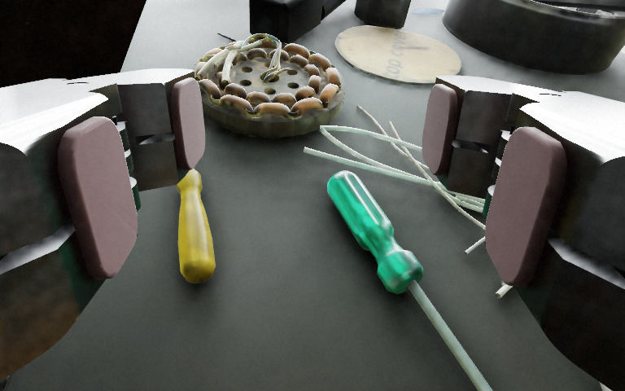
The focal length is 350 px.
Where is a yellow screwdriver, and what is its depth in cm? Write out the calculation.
Location: (196, 223)
Opposite edges: (179, 227), (209, 224)
Size in the image = √((209 - 179)² + (227 - 224)²) = 30 px
Physical size ≈ 1.6 cm
Distance = focal length × physical size / size in the image = 350 × 1.6 / 30 = 18.7 cm
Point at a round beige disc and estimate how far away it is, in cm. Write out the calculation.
Location: (402, 55)
Opposite edges: (335, 42), (460, 69)
Size in the image = √((460 - 335)² + (69 - 42)²) = 128 px
Physical size ≈ 14.7 cm
Distance = focal length × physical size / size in the image = 350 × 14.7 / 128 = 40.2 cm
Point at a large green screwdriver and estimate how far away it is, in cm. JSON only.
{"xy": [393, 268], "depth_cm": 18.5}
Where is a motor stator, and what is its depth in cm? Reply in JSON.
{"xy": [278, 95], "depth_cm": 27.5}
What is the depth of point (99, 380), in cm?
15.3
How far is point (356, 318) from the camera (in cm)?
18.5
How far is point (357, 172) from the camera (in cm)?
26.5
